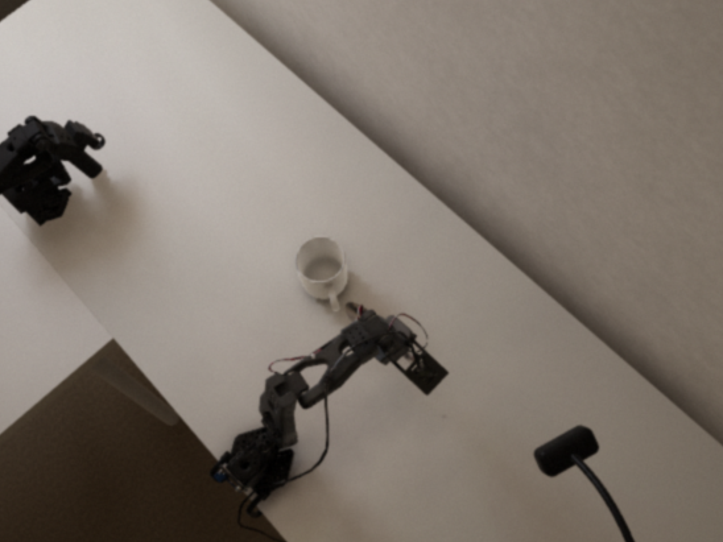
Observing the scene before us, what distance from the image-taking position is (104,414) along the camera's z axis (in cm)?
205.3

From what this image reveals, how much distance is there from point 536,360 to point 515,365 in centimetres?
3.6

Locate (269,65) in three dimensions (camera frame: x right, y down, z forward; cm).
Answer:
(-18.5, -41.3, 155.8)

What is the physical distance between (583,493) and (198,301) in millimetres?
716

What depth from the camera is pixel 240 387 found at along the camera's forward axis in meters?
1.308

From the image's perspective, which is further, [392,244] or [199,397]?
[392,244]

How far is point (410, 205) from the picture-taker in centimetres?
142.5

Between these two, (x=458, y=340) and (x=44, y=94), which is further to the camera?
(x=44, y=94)

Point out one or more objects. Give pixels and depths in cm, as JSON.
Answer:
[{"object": "white mug", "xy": [326, 261], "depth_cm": 138.1}]

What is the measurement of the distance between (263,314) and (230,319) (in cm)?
5.9

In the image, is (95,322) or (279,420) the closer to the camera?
(279,420)

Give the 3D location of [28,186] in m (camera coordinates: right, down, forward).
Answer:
(-0.613, -0.156, 1.394)

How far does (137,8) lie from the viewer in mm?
1630

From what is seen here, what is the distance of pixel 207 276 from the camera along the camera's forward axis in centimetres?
138.9

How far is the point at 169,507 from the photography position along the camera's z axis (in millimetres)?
1954

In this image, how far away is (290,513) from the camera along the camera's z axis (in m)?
1.226

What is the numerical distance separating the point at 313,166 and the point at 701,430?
79.8cm

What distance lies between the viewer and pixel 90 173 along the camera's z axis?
57.39 inches
